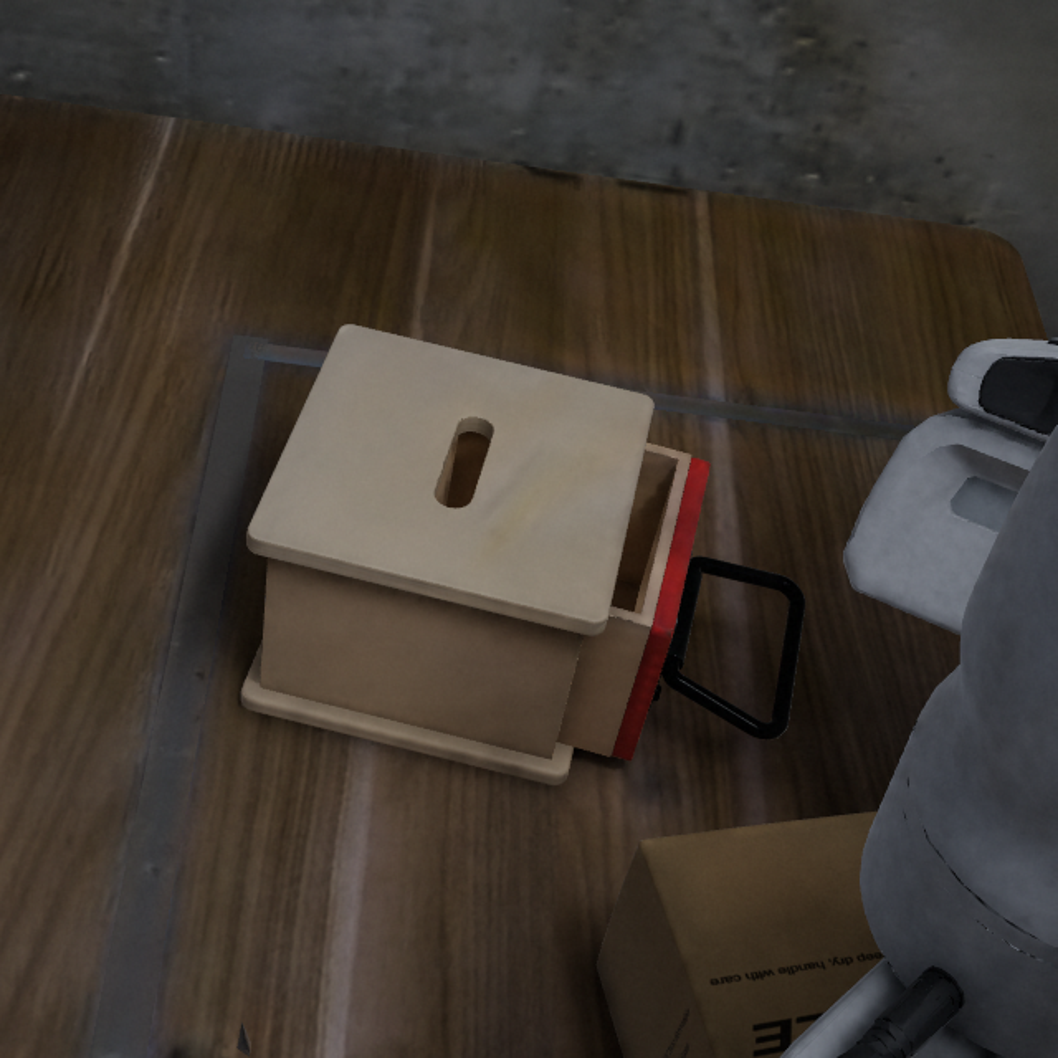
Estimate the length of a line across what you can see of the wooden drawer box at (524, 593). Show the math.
True span ~ 18.1 cm
Endpoints: (483, 768), (577, 378)
Span in pixels = sqrt((577 - 483)**2 + (768 - 378)**2) = 401 px
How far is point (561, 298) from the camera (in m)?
1.016
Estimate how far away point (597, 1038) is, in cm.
67.3
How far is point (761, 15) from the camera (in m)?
1.043
